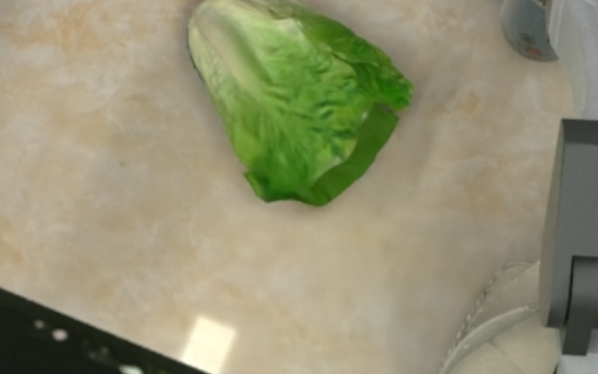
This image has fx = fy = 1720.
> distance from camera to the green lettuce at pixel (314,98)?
4.2 ft
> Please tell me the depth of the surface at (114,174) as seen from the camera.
4.5 ft
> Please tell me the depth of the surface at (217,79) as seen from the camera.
4.3 ft
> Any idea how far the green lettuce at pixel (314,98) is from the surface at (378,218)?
0.4 ft
